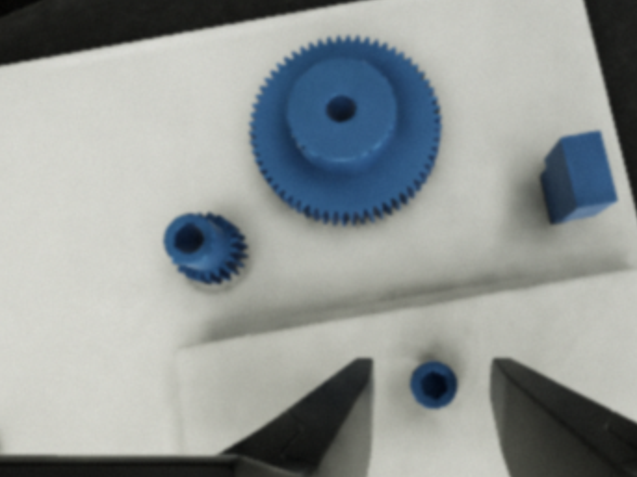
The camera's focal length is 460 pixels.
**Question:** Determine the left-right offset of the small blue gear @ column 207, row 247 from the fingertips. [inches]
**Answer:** left by 2.5 in

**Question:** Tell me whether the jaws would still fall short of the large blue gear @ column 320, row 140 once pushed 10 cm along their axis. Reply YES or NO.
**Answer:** NO

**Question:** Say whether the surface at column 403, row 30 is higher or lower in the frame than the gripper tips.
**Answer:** higher

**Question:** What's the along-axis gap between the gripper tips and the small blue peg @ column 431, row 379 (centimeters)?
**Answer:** 1.3 cm

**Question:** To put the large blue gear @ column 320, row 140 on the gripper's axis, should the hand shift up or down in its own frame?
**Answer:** up

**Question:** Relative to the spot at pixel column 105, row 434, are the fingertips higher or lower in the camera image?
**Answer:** higher

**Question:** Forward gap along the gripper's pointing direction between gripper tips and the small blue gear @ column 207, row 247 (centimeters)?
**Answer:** 3.2 cm

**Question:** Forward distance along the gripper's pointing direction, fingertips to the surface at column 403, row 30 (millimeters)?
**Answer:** 85 mm

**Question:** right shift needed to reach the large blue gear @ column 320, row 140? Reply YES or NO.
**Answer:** NO

